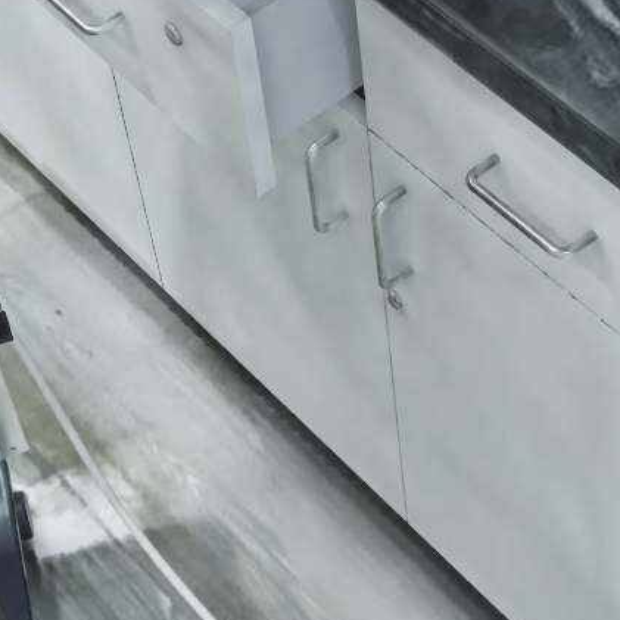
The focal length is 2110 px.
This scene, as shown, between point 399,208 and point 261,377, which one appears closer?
point 399,208

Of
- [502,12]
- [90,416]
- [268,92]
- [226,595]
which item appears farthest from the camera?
[90,416]

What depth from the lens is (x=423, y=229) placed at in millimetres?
1633

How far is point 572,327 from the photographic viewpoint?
1.52 m

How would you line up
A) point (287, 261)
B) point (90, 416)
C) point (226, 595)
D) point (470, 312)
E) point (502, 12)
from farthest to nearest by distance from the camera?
point (90, 416) > point (226, 595) > point (287, 261) > point (470, 312) > point (502, 12)

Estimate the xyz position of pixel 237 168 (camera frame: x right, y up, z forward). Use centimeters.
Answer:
(-5.4, 10.6, 157.8)

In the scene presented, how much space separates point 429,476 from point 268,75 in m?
0.53

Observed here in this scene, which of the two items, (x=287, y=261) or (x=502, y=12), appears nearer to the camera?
(x=502, y=12)

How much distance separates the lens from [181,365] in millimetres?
2270

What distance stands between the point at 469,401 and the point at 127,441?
567 mm

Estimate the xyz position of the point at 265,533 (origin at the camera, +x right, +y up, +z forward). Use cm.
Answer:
(-4.5, -22.6, 212.7)

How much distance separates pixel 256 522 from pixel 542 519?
0.45 meters

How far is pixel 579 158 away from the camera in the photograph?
4.389ft

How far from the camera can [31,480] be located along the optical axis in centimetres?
219.4

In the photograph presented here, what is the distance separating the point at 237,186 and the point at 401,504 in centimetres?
35.9

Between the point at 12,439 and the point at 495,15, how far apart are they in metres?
0.43

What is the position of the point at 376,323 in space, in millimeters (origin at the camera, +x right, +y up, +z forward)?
(57, -11, 1822)

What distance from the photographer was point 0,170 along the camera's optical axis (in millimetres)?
2473

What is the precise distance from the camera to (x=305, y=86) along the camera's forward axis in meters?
1.57

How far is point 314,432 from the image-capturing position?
212.2cm

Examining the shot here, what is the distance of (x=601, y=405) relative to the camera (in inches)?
61.20

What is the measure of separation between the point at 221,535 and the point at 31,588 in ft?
0.65

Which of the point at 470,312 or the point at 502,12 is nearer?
the point at 502,12
